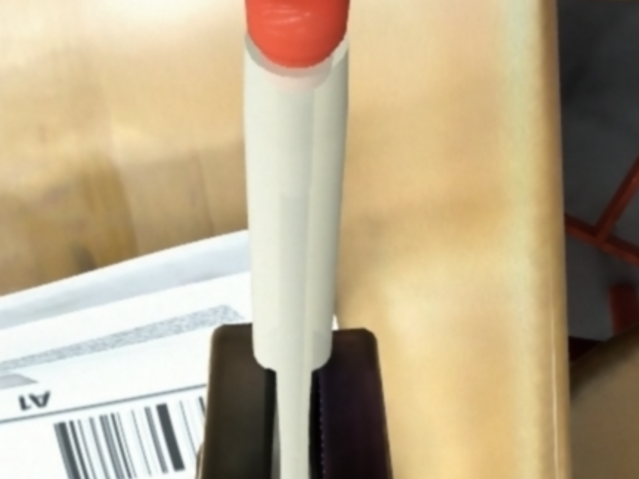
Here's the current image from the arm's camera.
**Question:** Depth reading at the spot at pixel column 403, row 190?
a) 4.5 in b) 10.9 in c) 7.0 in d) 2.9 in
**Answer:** b)

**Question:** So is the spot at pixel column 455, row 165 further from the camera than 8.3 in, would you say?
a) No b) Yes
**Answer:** b)

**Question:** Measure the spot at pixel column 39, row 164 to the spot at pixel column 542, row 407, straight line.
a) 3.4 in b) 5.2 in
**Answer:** b)

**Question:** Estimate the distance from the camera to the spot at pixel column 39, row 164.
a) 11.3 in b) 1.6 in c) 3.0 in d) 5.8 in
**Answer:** a)

